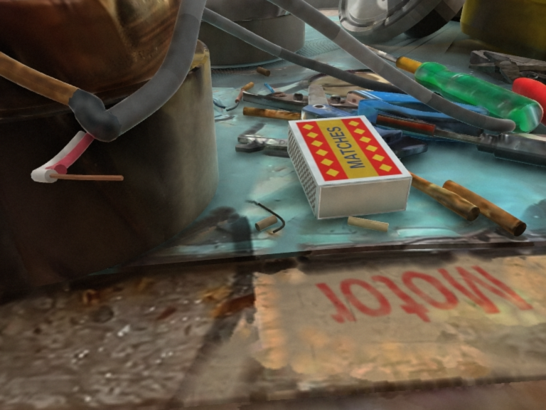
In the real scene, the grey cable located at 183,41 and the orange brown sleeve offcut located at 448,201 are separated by 10.2 cm, point to point.
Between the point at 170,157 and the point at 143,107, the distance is 3.1 cm.
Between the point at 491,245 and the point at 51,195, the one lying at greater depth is the point at 491,245.
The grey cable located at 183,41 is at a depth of 13.0 cm.
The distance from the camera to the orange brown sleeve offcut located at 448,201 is 16.6 cm.
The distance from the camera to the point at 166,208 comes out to 14.9 cm.
